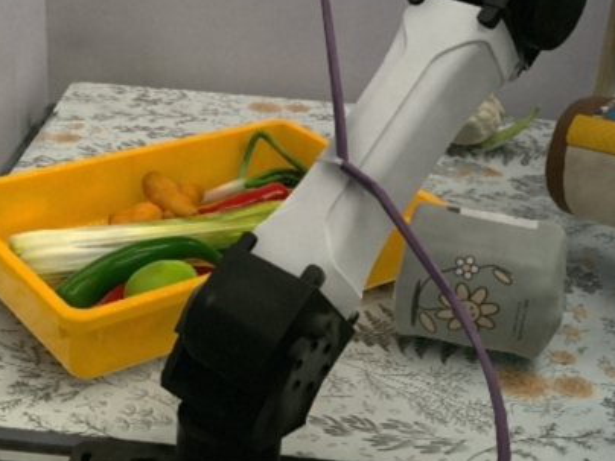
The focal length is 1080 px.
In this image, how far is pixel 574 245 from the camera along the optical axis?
103.8cm

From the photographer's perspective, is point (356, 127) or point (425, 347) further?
point (425, 347)

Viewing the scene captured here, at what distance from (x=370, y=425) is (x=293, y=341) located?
0.630ft

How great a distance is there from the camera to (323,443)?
73.2 centimetres

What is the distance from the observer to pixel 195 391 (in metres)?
0.619

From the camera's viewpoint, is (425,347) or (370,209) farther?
(425,347)

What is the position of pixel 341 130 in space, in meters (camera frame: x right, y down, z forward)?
(0.020, -0.058, 0.622)

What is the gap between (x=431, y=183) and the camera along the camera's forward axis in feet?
3.755

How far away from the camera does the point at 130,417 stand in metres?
0.738

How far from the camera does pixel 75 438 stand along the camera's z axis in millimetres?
718

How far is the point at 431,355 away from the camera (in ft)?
2.767

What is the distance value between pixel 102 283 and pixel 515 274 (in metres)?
0.315

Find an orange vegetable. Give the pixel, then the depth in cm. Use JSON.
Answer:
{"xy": [174, 206], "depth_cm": 95.2}

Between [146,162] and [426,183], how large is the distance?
31.1 cm

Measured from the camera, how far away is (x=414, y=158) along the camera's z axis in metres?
0.631

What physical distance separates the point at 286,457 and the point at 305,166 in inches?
16.48

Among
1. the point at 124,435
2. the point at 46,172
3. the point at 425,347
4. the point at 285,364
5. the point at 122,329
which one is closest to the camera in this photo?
the point at 285,364

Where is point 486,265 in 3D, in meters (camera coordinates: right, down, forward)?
(0.131, 0.026, 0.801)
